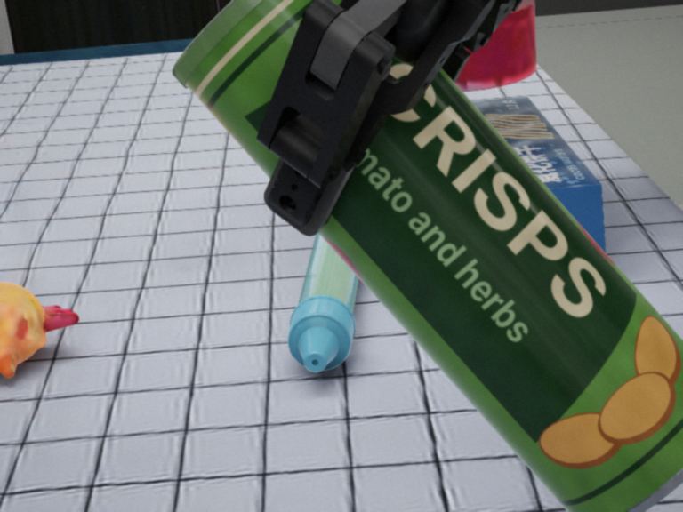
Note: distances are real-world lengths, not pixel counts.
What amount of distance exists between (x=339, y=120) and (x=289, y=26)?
0.223 feet

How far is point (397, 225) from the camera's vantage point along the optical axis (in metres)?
0.469

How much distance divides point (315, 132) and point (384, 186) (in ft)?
0.140

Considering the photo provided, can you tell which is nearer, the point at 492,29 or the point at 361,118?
the point at 361,118

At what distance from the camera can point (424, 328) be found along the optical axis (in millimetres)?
483

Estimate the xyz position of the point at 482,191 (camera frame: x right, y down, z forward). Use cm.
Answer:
(4.5, -2.1, 46.9)

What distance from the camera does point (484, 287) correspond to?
0.468 metres

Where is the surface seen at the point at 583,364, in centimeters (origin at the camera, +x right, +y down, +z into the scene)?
(7.7, 3.5, 46.8)

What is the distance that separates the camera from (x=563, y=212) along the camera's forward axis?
487mm

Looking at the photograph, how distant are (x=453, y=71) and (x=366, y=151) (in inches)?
2.36

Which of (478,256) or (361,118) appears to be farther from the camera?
(478,256)

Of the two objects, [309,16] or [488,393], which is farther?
[488,393]

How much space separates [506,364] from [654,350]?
0.160 ft

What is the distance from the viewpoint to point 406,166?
46.6 centimetres

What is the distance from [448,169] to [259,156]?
6.5 cm

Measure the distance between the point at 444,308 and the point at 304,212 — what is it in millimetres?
55

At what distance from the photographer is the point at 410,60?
1.441ft

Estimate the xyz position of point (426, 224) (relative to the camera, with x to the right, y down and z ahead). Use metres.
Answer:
(0.027, -0.010, 0.467)

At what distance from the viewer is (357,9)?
15.65 inches

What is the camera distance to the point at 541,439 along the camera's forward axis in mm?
480

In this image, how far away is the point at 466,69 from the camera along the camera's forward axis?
0.910 m
